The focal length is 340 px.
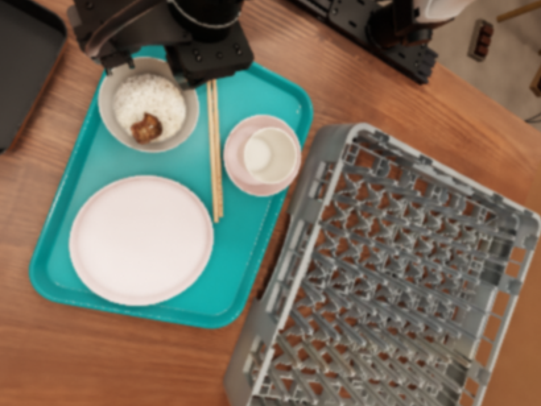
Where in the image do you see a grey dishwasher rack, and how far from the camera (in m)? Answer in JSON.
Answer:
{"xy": [438, 392], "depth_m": 0.755}

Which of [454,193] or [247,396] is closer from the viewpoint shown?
[247,396]

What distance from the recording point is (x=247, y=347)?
548mm

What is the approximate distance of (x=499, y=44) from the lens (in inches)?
64.86

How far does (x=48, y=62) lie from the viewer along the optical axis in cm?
43.4

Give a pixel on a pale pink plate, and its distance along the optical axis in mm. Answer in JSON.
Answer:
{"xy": [165, 237], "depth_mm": 511}

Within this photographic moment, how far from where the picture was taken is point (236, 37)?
296mm

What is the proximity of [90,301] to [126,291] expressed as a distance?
0.04 m

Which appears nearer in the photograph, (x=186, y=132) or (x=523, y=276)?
(x=186, y=132)

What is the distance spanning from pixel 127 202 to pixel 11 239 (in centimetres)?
14.5

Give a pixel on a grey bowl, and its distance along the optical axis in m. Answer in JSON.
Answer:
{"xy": [147, 66], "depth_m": 0.442}

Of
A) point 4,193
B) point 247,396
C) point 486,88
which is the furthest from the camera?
point 486,88

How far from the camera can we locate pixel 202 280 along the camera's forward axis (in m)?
0.54

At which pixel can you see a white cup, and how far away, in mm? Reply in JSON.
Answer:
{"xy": [271, 145], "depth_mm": 526}

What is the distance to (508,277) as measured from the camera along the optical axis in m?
0.68

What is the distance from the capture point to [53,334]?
492 mm

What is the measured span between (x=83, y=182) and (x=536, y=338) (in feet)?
2.88

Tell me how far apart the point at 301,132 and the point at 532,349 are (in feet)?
2.13

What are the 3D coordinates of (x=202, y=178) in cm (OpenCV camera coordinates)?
(-10.2, -3.8, 51.8)

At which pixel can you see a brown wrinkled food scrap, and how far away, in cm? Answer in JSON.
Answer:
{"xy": [141, 129], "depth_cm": 45.8}

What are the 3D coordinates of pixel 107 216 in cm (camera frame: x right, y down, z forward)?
(-22.4, 1.8, 48.1)

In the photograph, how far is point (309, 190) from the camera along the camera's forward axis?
1.738 feet
